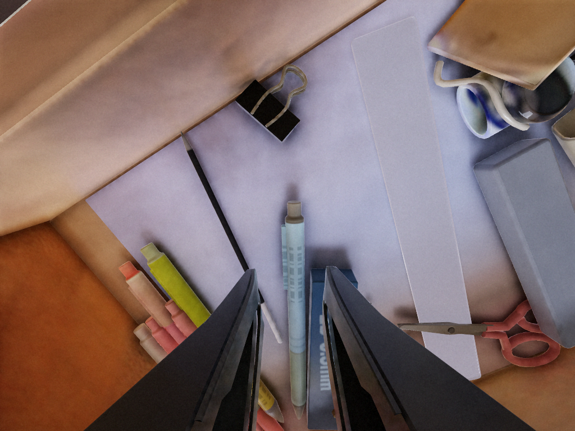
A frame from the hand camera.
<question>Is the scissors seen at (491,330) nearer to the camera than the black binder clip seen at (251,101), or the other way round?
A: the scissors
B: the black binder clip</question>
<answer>B</answer>
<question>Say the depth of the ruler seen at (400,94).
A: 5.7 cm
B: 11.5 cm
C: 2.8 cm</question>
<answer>B</answer>
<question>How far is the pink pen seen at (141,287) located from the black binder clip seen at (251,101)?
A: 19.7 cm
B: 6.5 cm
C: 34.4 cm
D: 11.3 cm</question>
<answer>D</answer>
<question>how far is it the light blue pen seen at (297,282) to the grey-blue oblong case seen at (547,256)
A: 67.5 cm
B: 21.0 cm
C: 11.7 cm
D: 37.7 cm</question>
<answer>C</answer>
